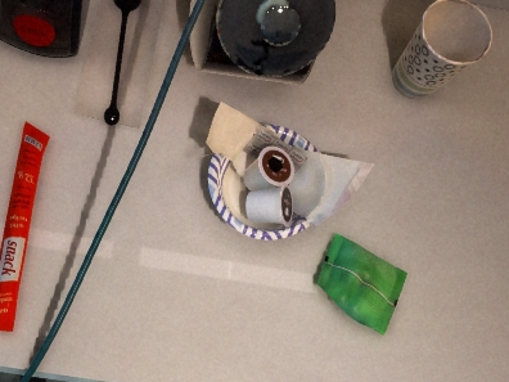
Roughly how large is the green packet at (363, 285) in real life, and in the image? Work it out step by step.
Real span: about 10.4 cm
Opposite edges: (322, 265), (397, 302)
Apparent span = sqrt((397 - 322)^2 + (302 - 265)^2) = 84 px
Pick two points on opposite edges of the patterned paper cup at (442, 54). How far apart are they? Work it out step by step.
Real span: about 12.8 cm
Opposite edges: (419, 98), (471, 3)
Apparent span = sqrt((471 - 419)^2 + (98 - 3)^2) = 108 px
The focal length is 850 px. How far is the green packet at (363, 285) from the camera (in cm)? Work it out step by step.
Distance = focal length * real span / apparent span = 850 * 10.4 / 84 = 105.2 cm
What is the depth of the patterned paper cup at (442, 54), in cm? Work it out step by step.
Distance = focal length * real span / apparent span = 850 * 12.8 / 108 = 100.7 cm
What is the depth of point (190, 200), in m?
1.033
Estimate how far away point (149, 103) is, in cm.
105.8
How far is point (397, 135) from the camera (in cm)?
109.3
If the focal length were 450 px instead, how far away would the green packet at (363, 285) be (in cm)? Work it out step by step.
Distance = focal length * real span / apparent span = 450 * 10.4 / 84 = 55.7 cm
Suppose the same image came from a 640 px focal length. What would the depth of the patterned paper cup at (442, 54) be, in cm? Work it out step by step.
Distance = focal length * real span / apparent span = 640 * 12.8 / 108 = 75.9 cm
